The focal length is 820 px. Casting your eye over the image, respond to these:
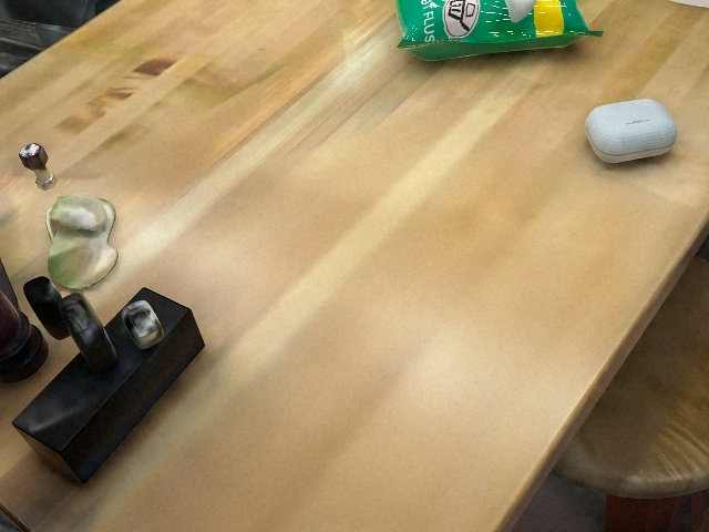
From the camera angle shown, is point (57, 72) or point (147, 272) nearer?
point (147, 272)

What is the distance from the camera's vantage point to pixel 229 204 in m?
0.631

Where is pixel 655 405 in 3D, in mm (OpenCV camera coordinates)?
(308, 142, 843)

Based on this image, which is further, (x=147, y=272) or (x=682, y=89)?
(x=682, y=89)

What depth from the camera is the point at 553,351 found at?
0.518 m

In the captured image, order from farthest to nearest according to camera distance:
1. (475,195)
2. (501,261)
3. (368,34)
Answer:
(368,34)
(475,195)
(501,261)

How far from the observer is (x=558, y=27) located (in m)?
0.686

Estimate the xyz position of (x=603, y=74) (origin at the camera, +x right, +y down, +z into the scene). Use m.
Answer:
(0.209, -0.160, 0.690)

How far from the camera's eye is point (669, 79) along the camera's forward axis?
0.678 m

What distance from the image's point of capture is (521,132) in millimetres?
653

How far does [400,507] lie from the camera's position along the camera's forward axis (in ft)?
1.514

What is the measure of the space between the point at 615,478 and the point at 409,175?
38.2 cm

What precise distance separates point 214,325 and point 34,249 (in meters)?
0.167

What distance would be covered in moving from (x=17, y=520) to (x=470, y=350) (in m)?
0.290

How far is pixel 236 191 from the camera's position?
25.19 inches

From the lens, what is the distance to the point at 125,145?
0.688 metres

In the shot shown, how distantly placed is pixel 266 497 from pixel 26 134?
414 millimetres
